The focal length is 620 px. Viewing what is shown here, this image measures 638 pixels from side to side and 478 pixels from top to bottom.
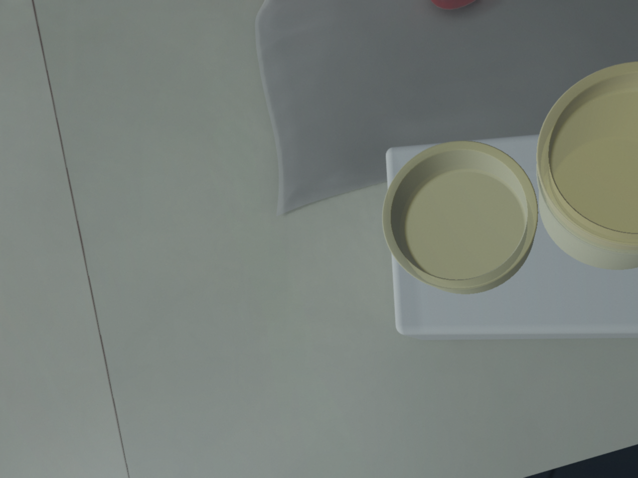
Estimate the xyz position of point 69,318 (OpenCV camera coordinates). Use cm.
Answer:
(-16.0, 5.1, 39.6)

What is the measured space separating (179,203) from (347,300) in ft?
0.414

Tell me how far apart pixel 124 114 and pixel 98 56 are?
53 millimetres

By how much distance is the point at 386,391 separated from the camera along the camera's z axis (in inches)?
12.67

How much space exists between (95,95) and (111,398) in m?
0.203

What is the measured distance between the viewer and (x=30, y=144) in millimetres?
435

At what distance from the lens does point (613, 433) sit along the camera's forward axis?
284mm

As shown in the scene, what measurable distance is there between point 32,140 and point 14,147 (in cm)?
1.6

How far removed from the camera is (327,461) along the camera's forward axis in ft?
1.066

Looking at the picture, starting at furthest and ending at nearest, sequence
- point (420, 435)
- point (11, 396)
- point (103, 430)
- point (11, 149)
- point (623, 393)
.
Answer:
point (11, 149)
point (11, 396)
point (103, 430)
point (420, 435)
point (623, 393)

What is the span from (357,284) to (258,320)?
2.41 inches

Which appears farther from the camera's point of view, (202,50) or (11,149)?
(11,149)

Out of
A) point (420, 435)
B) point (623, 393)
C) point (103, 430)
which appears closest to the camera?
point (623, 393)

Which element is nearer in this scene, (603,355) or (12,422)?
(603,355)

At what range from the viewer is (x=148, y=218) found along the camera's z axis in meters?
0.391

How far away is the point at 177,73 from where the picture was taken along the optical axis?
1.329ft

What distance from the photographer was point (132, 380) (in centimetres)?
37.2

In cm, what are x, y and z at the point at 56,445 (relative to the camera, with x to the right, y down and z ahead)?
(-16.2, 12.8, 38.1)

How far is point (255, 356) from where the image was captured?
0.349 meters

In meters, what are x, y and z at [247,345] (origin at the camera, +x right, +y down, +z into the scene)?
(-0.040, 0.061, 0.352)

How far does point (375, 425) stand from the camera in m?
0.320

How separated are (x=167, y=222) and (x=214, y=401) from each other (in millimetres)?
113

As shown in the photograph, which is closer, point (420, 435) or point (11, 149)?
point (420, 435)
